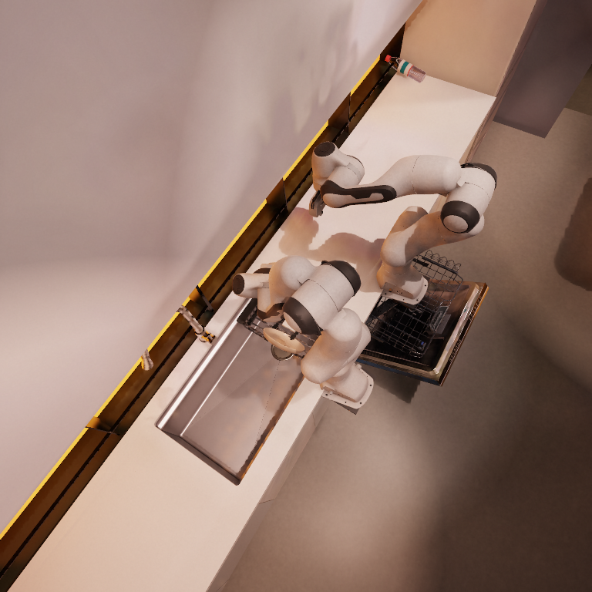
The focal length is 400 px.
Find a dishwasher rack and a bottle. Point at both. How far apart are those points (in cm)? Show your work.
Dishwasher rack: pixel (376, 314), depth ~ 198.3 cm
Bottle: pixel (399, 67), depth ~ 220.5 cm
Offset across the image ~ 137.2 cm
Depth offset = 220.5 - 198.3 = 22.2 cm
Distance = sqrt(offset across the image**2 + depth offset**2) = sqrt(137.2**2 + 22.2**2) = 139.0 cm
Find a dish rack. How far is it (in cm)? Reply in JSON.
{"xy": [247, 314], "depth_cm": 172.6}
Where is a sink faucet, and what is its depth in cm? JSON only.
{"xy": [211, 338], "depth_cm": 156.2}
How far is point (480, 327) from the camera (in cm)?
247.2
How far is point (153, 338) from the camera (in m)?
0.879
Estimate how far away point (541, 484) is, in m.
2.087
